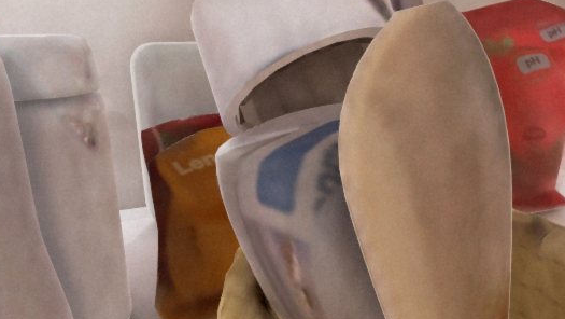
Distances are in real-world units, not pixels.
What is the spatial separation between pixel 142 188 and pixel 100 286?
0.638 ft

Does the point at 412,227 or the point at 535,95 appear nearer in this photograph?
the point at 412,227

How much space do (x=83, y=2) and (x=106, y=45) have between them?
0.102ft

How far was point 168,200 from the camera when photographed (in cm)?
21.5

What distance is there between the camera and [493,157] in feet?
0.181

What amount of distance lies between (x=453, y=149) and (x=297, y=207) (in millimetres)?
27

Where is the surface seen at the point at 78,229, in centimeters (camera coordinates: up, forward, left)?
(-3.0, 18.6, 8.6)

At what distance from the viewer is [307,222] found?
0.073m

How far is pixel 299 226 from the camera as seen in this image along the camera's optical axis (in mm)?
74

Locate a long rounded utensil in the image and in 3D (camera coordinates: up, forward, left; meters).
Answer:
(432,92), at (0.008, 0.057, -0.018)

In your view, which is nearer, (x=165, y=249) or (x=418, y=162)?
(x=418, y=162)

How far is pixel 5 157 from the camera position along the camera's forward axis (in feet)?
0.436

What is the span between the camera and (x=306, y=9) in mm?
80

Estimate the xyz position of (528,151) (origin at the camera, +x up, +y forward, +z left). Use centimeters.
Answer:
(0.4, 36.2, -18.9)

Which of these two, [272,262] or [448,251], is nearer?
[448,251]

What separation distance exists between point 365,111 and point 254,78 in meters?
0.029

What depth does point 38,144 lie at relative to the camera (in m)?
0.171

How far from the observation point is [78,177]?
0.181 m
